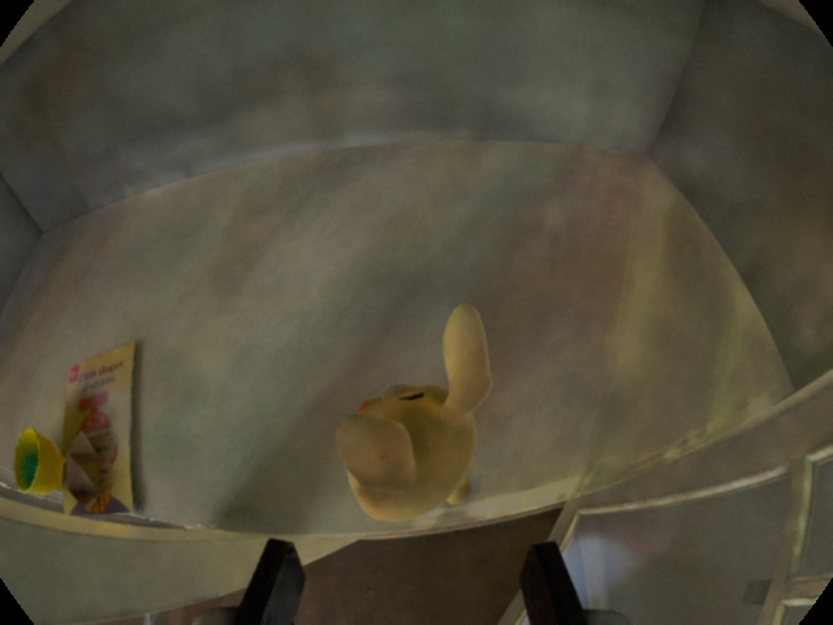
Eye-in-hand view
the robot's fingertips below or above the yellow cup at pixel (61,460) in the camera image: below
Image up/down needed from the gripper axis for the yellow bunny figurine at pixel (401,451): up
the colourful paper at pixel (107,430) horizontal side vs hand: left
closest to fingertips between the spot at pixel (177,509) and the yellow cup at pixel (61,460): the spot at pixel (177,509)
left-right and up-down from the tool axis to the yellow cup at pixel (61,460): left 0.301 m; down 0.070 m
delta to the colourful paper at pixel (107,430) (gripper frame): left 0.248 m; down 0.047 m; forward 0.088 m
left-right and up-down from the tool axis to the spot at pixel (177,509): left 0.160 m; down 0.079 m
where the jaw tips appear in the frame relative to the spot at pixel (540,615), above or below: above
